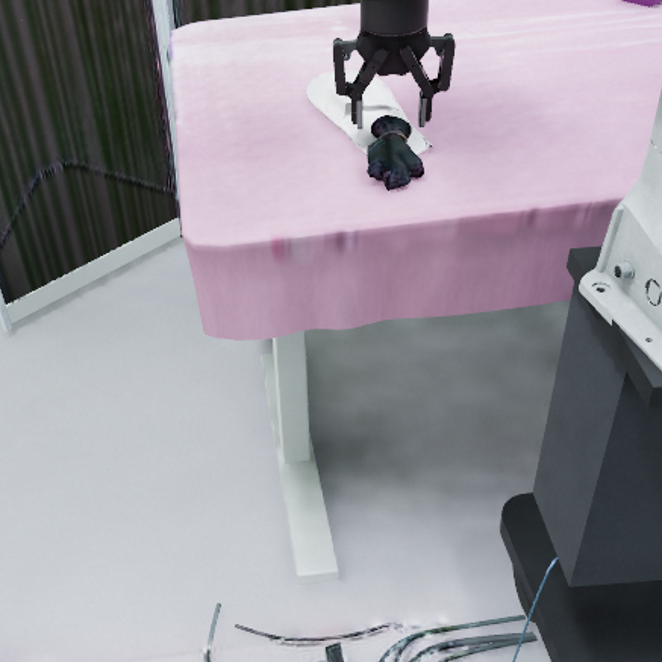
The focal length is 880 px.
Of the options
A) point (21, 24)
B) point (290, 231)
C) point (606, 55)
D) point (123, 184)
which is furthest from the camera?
point (123, 184)

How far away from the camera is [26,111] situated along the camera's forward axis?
179.5cm

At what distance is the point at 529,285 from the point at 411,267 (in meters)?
0.152

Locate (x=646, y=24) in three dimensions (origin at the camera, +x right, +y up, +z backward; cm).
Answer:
(47.4, 46.5, -139.5)

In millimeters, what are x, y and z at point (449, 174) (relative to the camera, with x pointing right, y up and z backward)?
(136, 182, -1046)

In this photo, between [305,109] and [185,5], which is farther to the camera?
[185,5]

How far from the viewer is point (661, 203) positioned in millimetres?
756

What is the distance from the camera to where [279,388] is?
1523mm

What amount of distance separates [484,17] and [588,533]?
34.34 inches

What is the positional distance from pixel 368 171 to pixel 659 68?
1.648 feet

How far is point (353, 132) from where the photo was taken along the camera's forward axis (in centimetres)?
112.8

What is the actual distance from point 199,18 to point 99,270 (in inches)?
25.07

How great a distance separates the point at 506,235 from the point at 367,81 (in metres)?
0.237

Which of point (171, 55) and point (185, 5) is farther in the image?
point (185, 5)

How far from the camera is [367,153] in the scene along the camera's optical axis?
1047mm

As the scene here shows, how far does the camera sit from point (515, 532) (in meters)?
1.380

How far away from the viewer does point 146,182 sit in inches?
83.57

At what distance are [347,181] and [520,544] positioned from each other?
2.138ft

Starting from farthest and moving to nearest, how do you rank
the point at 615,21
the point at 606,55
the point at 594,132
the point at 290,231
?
the point at 615,21
the point at 606,55
the point at 594,132
the point at 290,231

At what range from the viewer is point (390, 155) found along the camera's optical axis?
3.365ft

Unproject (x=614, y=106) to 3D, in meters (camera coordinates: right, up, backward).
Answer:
(0.361, 0.288, -1.175)

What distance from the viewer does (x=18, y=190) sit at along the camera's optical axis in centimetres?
186.0

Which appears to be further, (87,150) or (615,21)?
(87,150)
